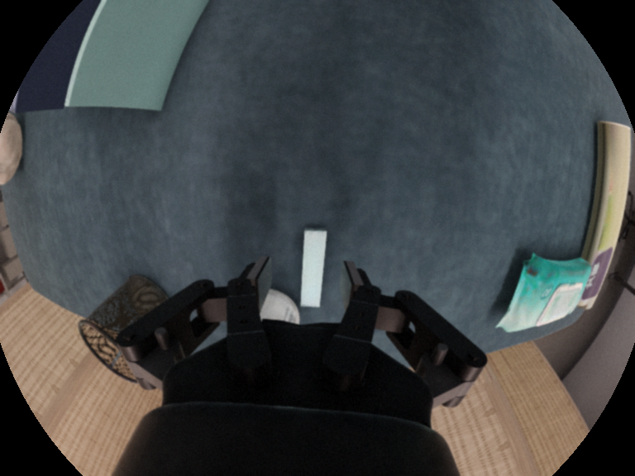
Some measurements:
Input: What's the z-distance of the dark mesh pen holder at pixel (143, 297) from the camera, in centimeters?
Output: 22.8
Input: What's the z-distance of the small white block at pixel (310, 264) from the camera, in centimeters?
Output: 19.9
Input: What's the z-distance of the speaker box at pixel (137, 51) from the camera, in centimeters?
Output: 8.4
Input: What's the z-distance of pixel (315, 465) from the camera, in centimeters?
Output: 1.7
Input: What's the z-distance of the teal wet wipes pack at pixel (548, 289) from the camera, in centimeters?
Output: 16.7
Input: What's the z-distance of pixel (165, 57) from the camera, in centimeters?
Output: 11.4
